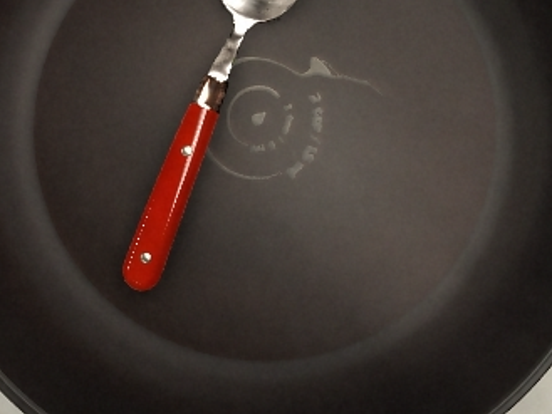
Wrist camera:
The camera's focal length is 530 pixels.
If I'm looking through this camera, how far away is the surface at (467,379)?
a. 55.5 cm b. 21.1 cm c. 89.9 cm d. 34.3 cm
b. 21.1 cm

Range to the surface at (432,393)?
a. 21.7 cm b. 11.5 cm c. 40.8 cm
a. 21.7 cm

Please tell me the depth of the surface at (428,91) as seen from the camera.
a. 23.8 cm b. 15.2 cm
a. 23.8 cm

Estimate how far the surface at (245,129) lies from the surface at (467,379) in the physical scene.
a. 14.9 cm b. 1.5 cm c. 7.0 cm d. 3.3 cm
a. 14.9 cm

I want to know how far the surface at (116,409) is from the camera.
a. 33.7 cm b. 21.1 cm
b. 21.1 cm

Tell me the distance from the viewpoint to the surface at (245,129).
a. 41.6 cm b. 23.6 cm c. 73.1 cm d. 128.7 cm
b. 23.6 cm

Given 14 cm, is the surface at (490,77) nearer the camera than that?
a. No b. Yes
a. No

